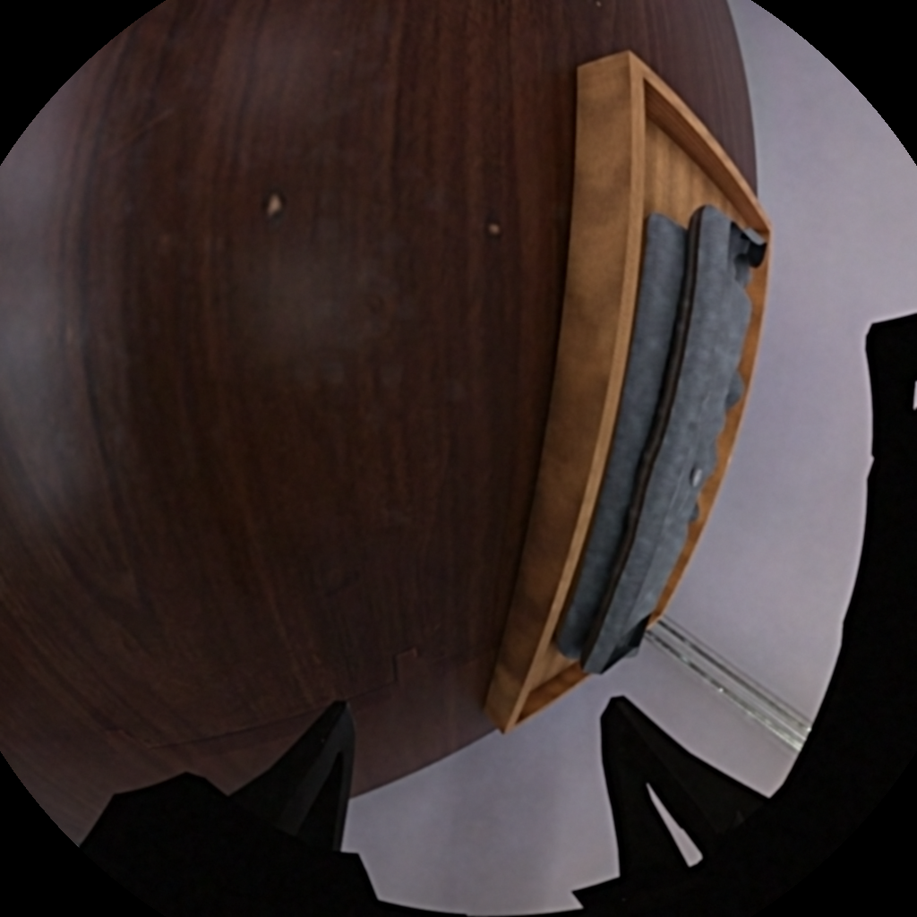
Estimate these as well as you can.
1. Please report the distance between the fingertips and point (507, 769). Use a full sentence.
Point (507, 769) sits 307 mm from the gripper's fingertips.
2. If the gripper were to line up with the wooden tray located at (594, 398), would it shift left or right? Use a full sentence.
Relative to the end effector, the wooden tray located at (594, 398) falls on the right.
3. vertical offset, wrist-cam image, gripper line to the wooden tray located at (594, 398)
Use a full sentence.
The gripper's vertical error to the wooden tray located at (594, 398), expressed in its own frame, is 82 mm up.
4. How far is point (171, 441) from where the picture was taken? Use a full sentence.
The camera is separated from point (171, 441) by 74 mm.
5. Point (561, 675), relative to the gripper: left side or right side? Use a full sentence.
For alignment with point (561, 675), the direction of travel is right.
6. Left or right: where is point (171, 441) relative to the jaws? Use a full sentence.
With respect to the fingers, point (171, 441) is located on the left.
